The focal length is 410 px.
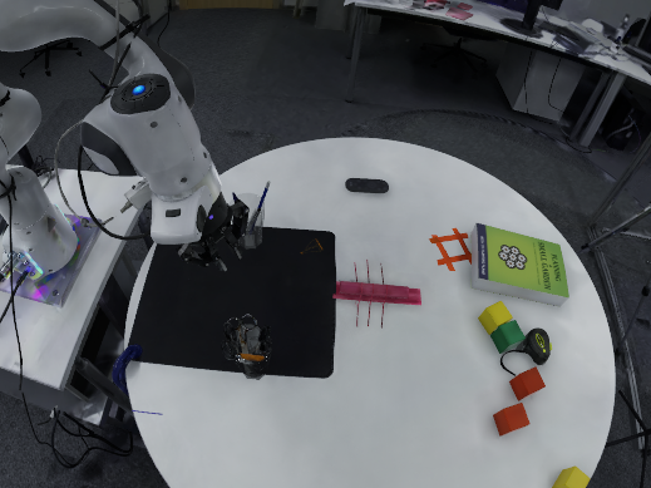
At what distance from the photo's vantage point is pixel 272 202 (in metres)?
1.045

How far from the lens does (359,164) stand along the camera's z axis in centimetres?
116.2

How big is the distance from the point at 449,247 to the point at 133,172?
0.778 meters

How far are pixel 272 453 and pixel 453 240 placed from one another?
2.209ft

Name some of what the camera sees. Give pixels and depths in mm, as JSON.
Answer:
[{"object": "green book", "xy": [538, 276], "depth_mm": 914}, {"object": "yellow cube", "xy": [566, 487], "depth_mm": 602}, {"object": "pinkish-red tube", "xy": [413, 297], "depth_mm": 901}]

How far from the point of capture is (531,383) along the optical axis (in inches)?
29.00

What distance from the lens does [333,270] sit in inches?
36.62

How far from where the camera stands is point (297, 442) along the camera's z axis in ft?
2.272

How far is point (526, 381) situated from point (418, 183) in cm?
62.2

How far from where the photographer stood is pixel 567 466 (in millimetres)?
670

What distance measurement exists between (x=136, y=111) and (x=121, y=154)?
7.6 centimetres

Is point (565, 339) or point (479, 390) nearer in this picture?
point (479, 390)

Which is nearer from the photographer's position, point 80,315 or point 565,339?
point 80,315

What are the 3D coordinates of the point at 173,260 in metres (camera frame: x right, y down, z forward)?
(-0.354, 0.036, 0.911)

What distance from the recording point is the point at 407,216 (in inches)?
41.52

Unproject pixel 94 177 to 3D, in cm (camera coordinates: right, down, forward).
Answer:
(-65.8, -19.3, 103.4)

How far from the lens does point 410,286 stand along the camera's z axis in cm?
92.2
